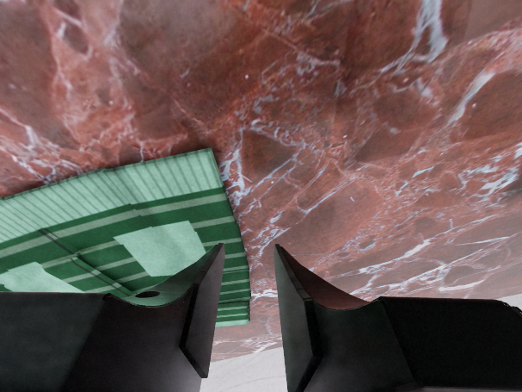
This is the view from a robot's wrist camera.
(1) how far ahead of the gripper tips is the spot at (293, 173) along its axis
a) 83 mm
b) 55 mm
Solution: b) 55 mm
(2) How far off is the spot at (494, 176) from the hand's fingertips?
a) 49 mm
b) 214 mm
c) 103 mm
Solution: b) 214 mm
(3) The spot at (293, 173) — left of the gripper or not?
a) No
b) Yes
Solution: a) No
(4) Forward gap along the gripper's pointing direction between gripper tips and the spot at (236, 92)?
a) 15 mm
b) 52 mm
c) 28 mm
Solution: b) 52 mm
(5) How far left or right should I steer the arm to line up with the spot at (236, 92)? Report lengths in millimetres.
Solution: left: 8 mm
